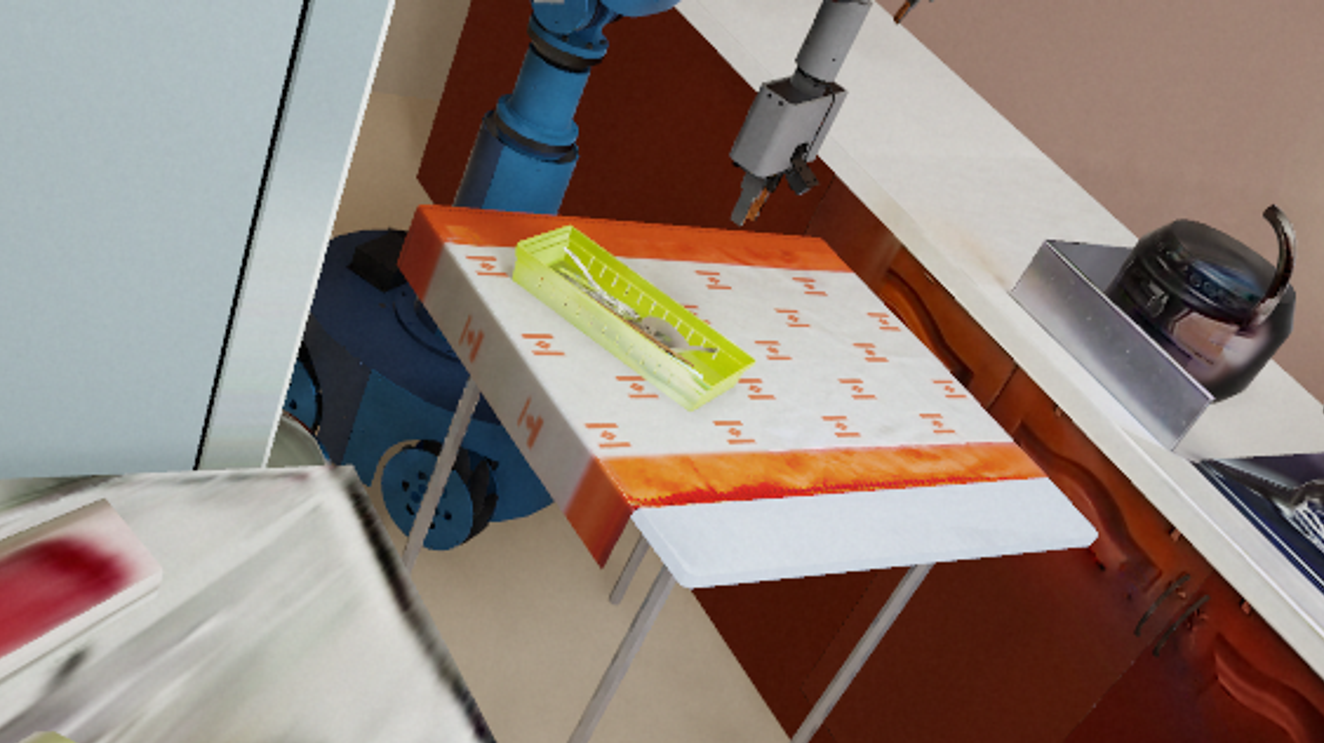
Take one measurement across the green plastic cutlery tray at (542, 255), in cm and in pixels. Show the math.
True span ≈ 31.0 cm
Edges: (522, 240), (728, 390)
Span in pixels = sqrt((728 - 522)^2 + (390 - 240)^2) = 255 px
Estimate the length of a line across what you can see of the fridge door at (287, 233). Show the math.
True span ≈ 5.7 cm
Edges: (251, 224), (326, 243)
Span in pixels = sqrt((326 - 251)^2 + (243 - 224)^2) = 77 px
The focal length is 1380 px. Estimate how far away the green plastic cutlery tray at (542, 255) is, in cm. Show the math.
Distance = focal length * true span / span in pixels = 1380 * 31.0 / 255 = 167.8 cm
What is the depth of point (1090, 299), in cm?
189.5
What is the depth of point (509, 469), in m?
2.340
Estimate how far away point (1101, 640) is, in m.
1.874
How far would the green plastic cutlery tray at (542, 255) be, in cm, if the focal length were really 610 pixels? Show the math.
Distance = focal length * true span / span in pixels = 610 * 31.0 / 255 = 74.2 cm
